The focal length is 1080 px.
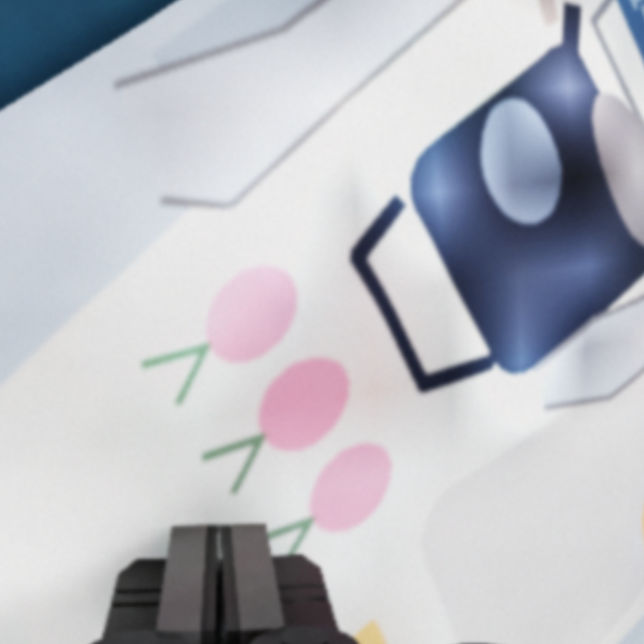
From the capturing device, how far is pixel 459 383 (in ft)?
0.558

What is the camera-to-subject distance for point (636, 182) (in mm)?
187

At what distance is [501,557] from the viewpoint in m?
0.184

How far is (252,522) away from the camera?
0.514 ft

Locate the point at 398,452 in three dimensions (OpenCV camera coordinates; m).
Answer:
(0.012, 0.020, 0.167)

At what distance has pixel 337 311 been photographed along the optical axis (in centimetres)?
15.9

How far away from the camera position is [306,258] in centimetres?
15.6

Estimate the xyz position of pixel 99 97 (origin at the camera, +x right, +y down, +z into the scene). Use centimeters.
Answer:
(-2.9, -2.9, 14.1)

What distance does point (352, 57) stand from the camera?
6.22 inches

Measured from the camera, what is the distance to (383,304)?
6.38 inches

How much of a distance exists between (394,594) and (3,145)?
0.091 metres

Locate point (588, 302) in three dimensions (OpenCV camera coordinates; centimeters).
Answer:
(4.4, -0.3, 18.1)

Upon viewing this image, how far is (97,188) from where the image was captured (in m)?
0.141
